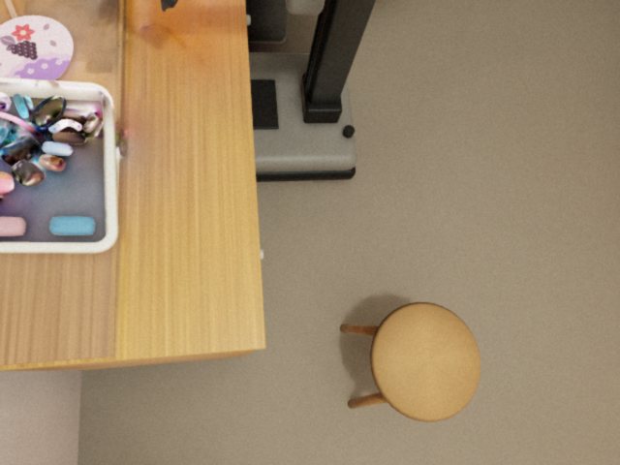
[request] If you measured from the camera, would the pale pink block near (9, 223) or the spot at pixel (570, 397) be closer?
[reply] the pale pink block near (9, 223)
[request] What's farther from the viewpoint: the spot at pixel (29, 91) or the spot at pixel (485, 54)?
[reply] the spot at pixel (485, 54)
[request] Find the distance between the spot at pixel (261, 391) and the camera. (Unit: metres)
[reply] 1.59 meters
[request] If you measured from the camera, how much farther would the spot at pixel (536, 76) be than the spot at pixel (453, 462)? (Unit: metres)
[reply] 0.53 meters
[request] In this picture, how far from the camera is the spot at pixel (2, 30)? (Unit: metres)
[reply] 0.95 meters
[request] Estimate the true distance between the spot at pixel (261, 391) and the spot at pixel (536, 76). (Unit: metres)
[reply] 1.84 meters
